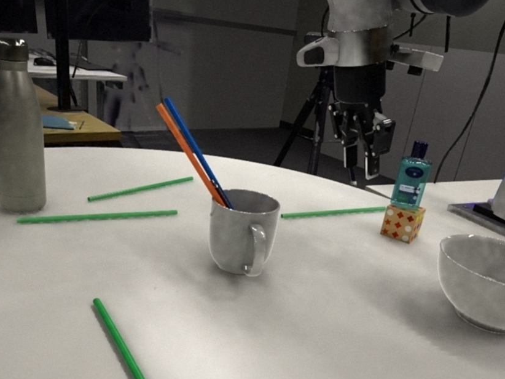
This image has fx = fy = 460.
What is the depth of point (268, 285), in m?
0.60
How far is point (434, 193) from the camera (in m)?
1.12
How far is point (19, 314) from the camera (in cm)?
48.4
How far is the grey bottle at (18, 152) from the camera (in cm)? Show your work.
True span ≈ 22.0 cm
Edges: (12, 60), (23, 212)
Span in the image = √((23 − 12)² + (212 − 60)²) = 152 px
Depth = focal length × true span / span in the image = 460 × 22.0 / 152 = 66.6 cm
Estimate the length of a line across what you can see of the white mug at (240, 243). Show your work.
True span ≈ 12.3 cm
Edges: (237, 274), (247, 189)
Span in the image = √((247 − 237)² + (274 − 189)²) = 86 px
